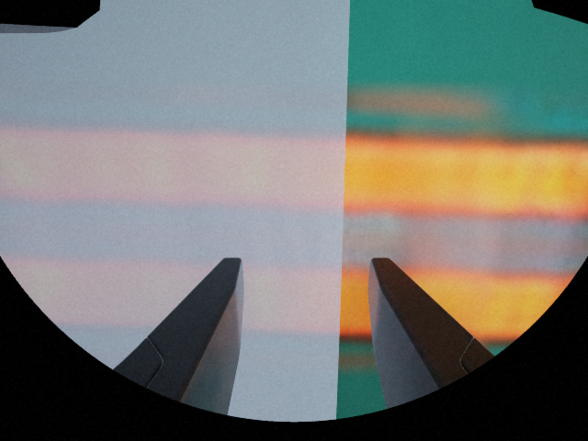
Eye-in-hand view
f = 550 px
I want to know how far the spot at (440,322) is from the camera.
Around 3.8 inches
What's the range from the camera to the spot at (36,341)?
Around 0.6 inches
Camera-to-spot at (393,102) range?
Around 5.0 inches
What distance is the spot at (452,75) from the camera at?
Around 4.9 inches
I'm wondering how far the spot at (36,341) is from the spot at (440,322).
Around 3.5 inches
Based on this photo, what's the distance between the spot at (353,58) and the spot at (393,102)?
Around 0.5 inches
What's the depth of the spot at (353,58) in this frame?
Around 4.9 inches
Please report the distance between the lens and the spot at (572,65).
Around 4.9 inches
